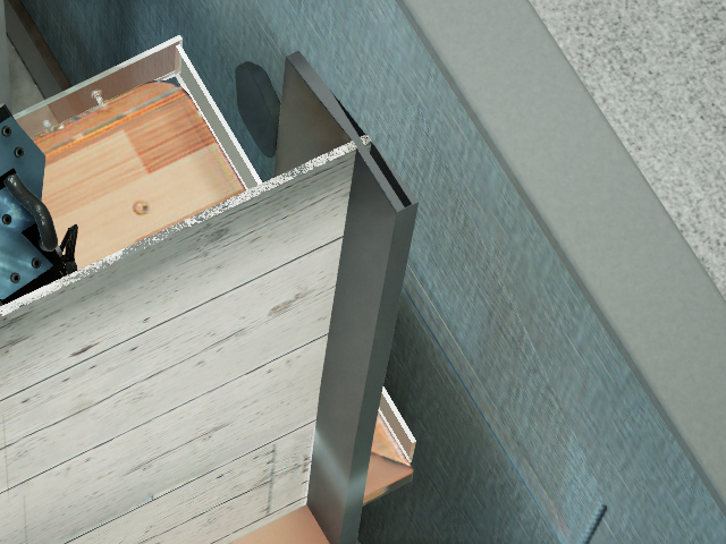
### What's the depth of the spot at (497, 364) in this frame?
1.82 meters

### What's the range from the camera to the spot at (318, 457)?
1.72 meters

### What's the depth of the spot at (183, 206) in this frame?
1.86 meters

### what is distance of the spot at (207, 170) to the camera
1.87 meters

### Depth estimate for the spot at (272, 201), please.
1.43 meters

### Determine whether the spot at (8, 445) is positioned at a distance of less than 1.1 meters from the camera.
no

